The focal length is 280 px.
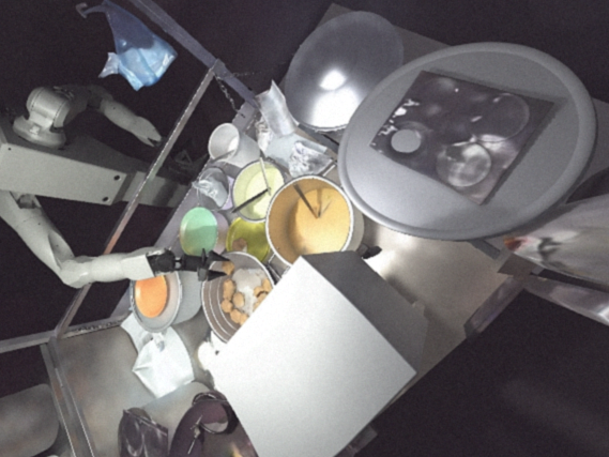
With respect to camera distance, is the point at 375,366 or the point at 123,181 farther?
the point at 123,181

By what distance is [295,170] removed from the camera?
1.104 m

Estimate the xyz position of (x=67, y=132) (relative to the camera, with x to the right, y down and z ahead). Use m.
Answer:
(-1.055, -0.430, 1.101)

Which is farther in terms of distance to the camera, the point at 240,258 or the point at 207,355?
the point at 207,355

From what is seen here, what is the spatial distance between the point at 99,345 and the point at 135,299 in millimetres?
451

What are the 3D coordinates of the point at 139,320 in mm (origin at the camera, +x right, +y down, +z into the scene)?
(-838, 466, 1323)

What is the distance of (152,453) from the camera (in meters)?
0.995

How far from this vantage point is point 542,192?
702mm

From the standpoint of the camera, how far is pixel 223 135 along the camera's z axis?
1240 mm

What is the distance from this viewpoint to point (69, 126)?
45.14 inches

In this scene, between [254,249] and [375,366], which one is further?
[254,249]

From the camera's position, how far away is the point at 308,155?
3.497 feet

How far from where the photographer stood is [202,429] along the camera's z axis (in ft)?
2.907

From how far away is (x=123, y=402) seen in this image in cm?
132.7

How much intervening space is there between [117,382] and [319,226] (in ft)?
4.473

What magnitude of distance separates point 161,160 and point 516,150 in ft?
3.822

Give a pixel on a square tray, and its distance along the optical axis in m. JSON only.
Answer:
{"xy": [429, 95], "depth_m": 0.791}

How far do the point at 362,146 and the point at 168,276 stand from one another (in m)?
1.047

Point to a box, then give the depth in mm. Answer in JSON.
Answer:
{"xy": [313, 328], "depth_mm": 497}
